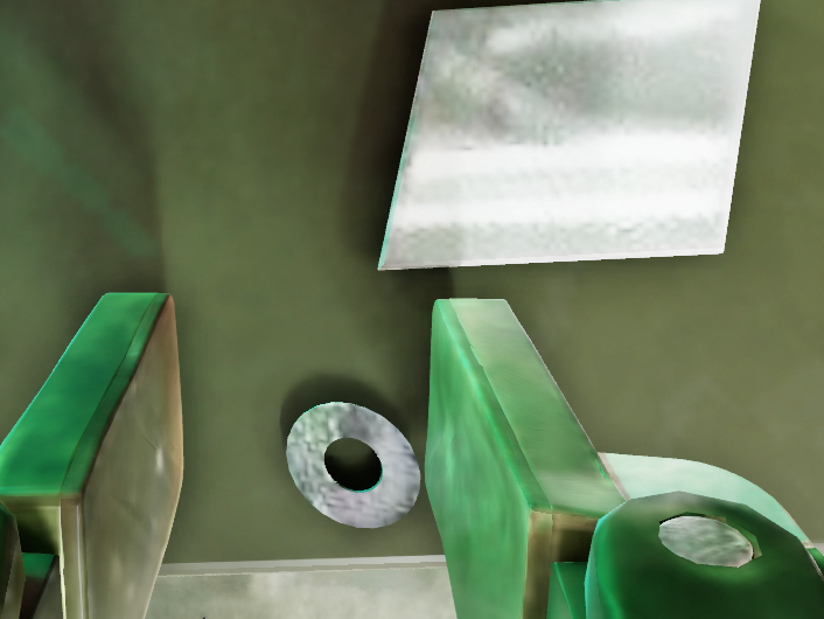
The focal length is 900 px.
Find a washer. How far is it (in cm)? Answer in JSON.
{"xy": [399, 493], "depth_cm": 9.8}
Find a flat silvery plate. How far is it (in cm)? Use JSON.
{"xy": [510, 159], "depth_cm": 10.0}
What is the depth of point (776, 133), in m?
0.10
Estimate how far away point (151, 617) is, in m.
0.85
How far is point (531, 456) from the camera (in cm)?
6.2
